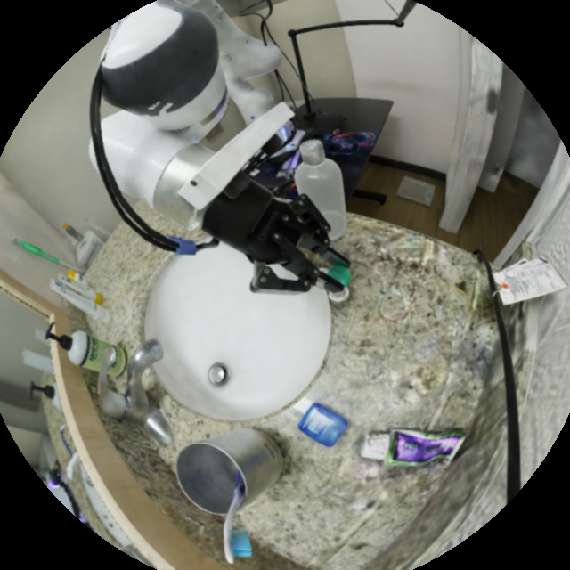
Seen from the camera, the tap located at (145, 357) lies at a depth of 0.252 m.
The image puts the point at (292, 227) at a depth of 0.227 m.
Depth comparison of the blue small container located at (321, 426) and the black power cord located at (506, 362): the farther is the blue small container.
The z-distance from the camera to the metal gray cup located at (251, 452) is 0.160 m.
Seen from the camera, the point at (427, 150) lies at a depth of 1.261 m.
Between the point at (368, 438) and the point at (411, 302), the greater distance from the camera belongs to the point at (411, 302).
Between the point at (152, 232) and the point at (305, 243), the one more in the foreground is the point at (152, 232).
Between the blue small container located at (321, 426) and the black power cord located at (506, 362), the distance is 0.198 m.
